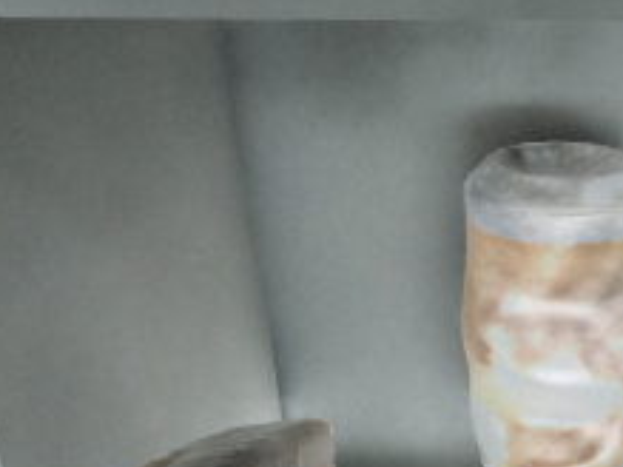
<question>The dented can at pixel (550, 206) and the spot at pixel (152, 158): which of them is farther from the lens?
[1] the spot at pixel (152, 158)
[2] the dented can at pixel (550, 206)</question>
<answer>1</answer>
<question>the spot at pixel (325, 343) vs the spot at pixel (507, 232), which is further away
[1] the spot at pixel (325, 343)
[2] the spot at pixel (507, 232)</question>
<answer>1</answer>
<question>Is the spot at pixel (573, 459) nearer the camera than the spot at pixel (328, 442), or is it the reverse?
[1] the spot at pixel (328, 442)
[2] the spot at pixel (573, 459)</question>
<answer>1</answer>
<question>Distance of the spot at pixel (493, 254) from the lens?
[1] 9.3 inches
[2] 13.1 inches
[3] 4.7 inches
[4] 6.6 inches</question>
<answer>4</answer>
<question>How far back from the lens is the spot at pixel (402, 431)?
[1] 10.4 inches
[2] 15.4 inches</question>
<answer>1</answer>
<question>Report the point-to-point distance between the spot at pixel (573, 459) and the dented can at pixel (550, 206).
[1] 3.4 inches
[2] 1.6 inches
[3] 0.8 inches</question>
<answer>1</answer>
